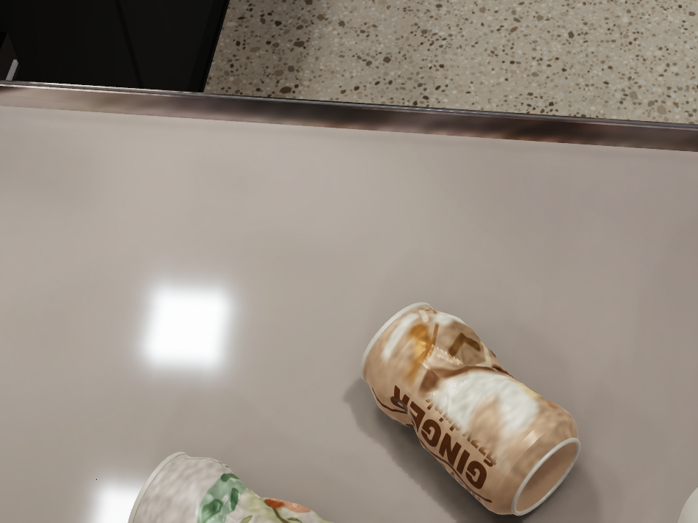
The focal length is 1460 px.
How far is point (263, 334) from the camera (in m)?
0.843
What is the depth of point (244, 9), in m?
2.138
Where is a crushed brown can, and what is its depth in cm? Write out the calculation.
Location: (440, 378)
Endpoints: (378, 330), (557, 486)
Apparent size = √((557 - 378)² + (486 - 330)²) = 237 px
Real size ≈ 12.4 cm
Distance from the camera = focal length · real size / apparent size = 1460 · 12.4 / 237 = 76.4 cm
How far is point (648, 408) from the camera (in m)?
0.803
